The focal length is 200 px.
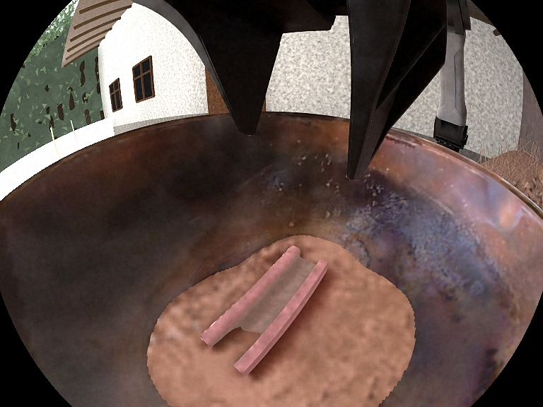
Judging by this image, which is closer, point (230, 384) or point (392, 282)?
point (230, 384)

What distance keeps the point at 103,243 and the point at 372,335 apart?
263mm

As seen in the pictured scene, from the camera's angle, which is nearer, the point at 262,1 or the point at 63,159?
the point at 262,1

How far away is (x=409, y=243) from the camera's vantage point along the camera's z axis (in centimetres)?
18.0

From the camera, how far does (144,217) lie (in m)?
0.195

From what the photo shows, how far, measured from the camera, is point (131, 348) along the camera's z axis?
9.4 cm

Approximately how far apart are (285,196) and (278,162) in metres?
0.057

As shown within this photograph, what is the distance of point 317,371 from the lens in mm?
100

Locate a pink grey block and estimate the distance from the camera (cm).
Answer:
(276, 312), 15.1 cm

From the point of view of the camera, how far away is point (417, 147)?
218mm

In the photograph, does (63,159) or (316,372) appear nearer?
(316,372)

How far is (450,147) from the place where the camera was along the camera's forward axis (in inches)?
11.90

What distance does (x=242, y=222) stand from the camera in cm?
24.6

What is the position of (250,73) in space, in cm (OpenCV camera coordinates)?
(-1.3, -7.9, 10.1)

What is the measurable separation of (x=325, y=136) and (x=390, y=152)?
105 millimetres

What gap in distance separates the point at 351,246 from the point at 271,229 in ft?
0.332

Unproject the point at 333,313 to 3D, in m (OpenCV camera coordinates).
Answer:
(0.054, 0.096, 0.148)

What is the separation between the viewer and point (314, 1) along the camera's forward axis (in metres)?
0.060
